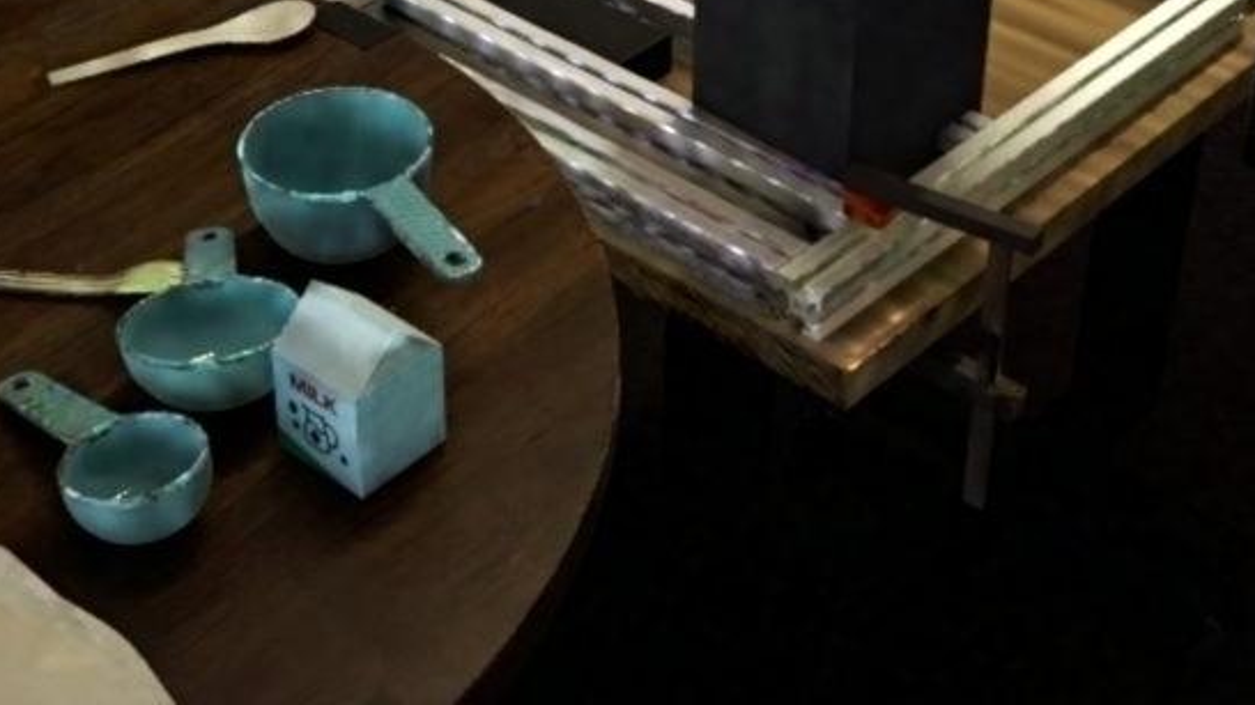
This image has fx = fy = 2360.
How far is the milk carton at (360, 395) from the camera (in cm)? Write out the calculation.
Actual size ≈ 8.4 cm
Edge pixels: (275, 344), (439, 443)
Apparent size = √((439 − 275)² + (443 − 344)²) = 192 px
Distance = focal length × actual size ÷ apparent size = 2360 × 8.4 ÷ 192 = 103.2 cm
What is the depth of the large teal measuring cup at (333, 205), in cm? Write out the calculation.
Actual size ≈ 8.0 cm
Edge pixels: (269, 230), (429, 170)
Apparent size = √((429 − 269)² + (230 − 170)²) = 171 px
Distance = focal length × actual size ÷ apparent size = 2360 × 8.0 ÷ 171 = 110.4 cm
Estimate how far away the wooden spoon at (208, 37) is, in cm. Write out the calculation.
Actual size ≈ 14.8 cm
Edge pixels: (49, 78), (314, 11)
Apparent size = √((314 − 49)² + (78 − 11)²) = 273 px
Distance = focal length × actual size ÷ apparent size = 2360 × 14.8 ÷ 273 = 127.9 cm
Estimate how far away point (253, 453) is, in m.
1.016
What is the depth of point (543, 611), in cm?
95.2
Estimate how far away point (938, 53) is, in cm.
154.7
